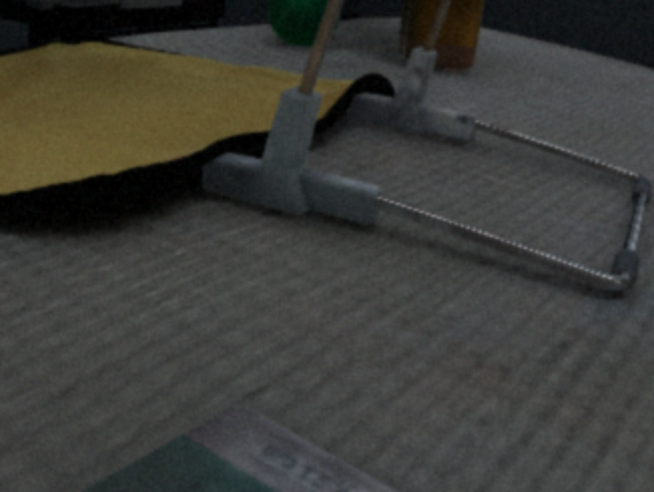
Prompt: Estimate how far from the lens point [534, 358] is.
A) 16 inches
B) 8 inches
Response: B

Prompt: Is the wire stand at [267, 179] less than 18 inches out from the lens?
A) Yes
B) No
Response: A

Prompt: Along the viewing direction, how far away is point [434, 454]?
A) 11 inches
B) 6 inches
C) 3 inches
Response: B

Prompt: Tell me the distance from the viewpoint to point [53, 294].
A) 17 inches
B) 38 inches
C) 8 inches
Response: C

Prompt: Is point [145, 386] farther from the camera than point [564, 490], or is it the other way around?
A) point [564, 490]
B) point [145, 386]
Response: B

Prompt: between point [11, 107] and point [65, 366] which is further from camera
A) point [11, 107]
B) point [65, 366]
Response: A

